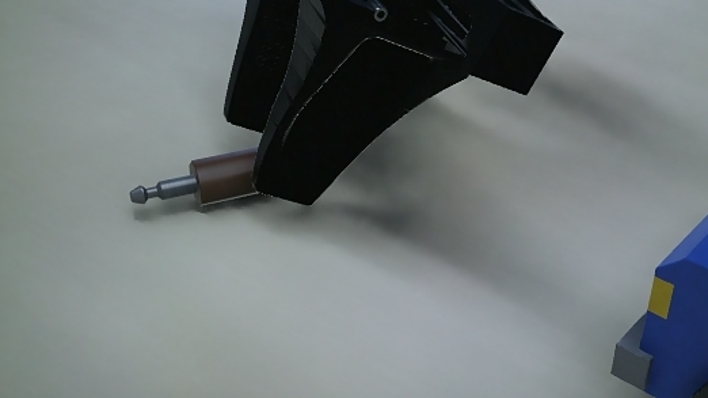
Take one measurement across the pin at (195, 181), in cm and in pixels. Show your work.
True size ≈ 1.5 cm
Edges: (191, 160), (200, 206)
Size in pixels = sqrt((200 - 191)^2 + (206 - 160)^2) = 47 px
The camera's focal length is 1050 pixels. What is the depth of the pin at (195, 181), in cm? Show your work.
Distance from the camera = focal length * true size / size in pixels = 1050 * 1.5 / 47 = 33.5 cm
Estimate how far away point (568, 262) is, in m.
0.321
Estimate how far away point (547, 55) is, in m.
0.265
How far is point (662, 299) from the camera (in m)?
0.235
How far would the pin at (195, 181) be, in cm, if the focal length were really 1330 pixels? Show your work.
Distance from the camera = focal length * true size / size in pixels = 1330 * 1.5 / 47 = 42.4 cm
